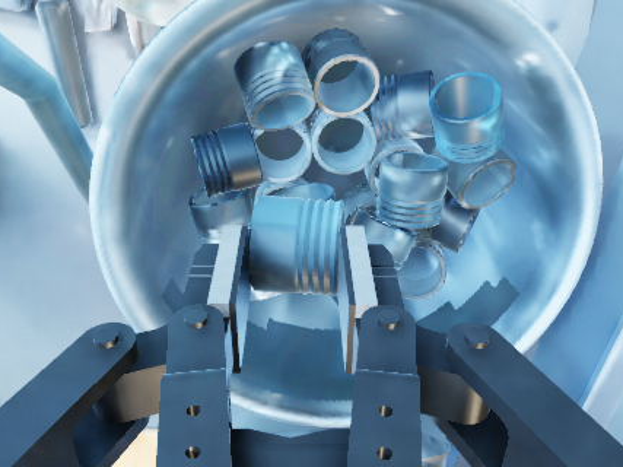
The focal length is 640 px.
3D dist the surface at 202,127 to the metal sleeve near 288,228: 5.2 in
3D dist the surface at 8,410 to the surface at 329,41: 7.6 in
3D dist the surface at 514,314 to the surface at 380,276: 5.5 in
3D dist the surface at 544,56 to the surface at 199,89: 5.5 in
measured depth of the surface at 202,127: 11.5 in
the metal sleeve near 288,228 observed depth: 7.0 in
